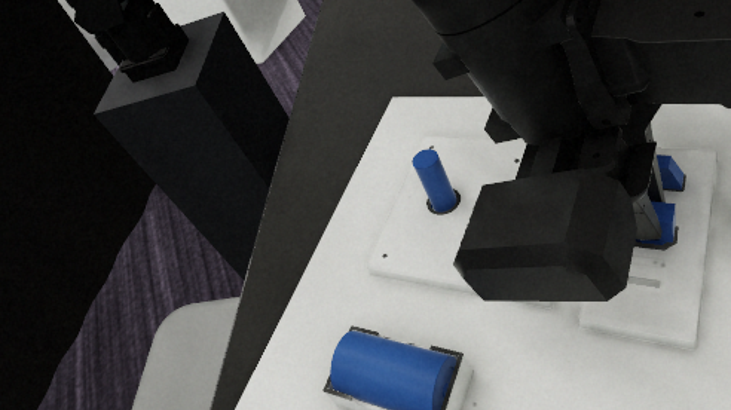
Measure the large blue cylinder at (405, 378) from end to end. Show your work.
Real span ≈ 6.0 cm
Edge pixels: (331, 359), (447, 389)
Span in the image = √((447 − 331)² + (389 − 359)²) = 120 px
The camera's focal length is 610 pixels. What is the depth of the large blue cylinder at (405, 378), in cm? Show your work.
Depth = focal length × real span ÷ span in the image = 610 × 6.0 ÷ 120 = 30.5 cm
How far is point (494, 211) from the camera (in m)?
0.238
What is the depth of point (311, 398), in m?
0.342
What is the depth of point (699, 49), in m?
0.201
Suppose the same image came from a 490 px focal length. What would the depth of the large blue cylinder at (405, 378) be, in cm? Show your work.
Depth = focal length × real span ÷ span in the image = 490 × 6.0 ÷ 120 = 24.5 cm
